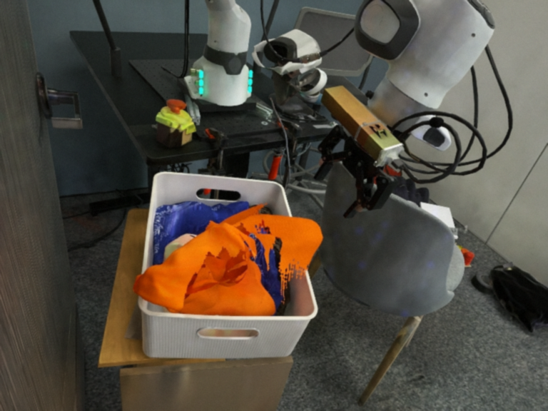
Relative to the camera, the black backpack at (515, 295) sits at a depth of 187 centimetres.
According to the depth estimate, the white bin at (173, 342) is 67 centimetres from the camera.
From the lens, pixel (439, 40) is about 50 centimetres away.
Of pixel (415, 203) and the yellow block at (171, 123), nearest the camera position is the yellow block at (171, 123).
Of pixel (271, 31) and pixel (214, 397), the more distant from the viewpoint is pixel (271, 31).
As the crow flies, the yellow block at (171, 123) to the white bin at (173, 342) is 51 centimetres.
